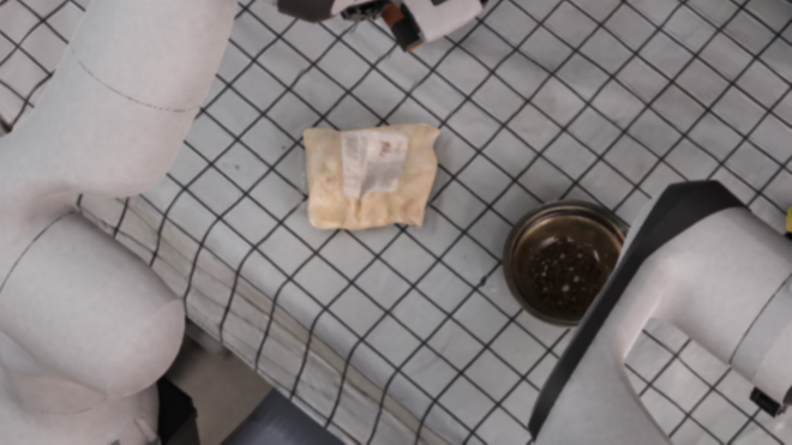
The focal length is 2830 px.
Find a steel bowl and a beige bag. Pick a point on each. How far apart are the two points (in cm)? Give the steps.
Steel bowl: at (527, 239), depth ≈ 277.0 cm
Beige bag: at (381, 190), depth ≈ 279.4 cm
Difference in the image plane ≈ 15.1 cm
Depth difference = 279.4 - 277.0 = 2.4 cm
Straight-line distance = √(difference in the image plane² + depth difference²) = √(15.1² + 2.4²) = 15.3 cm
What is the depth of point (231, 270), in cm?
280.9
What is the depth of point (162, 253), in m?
2.880
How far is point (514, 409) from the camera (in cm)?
272.2
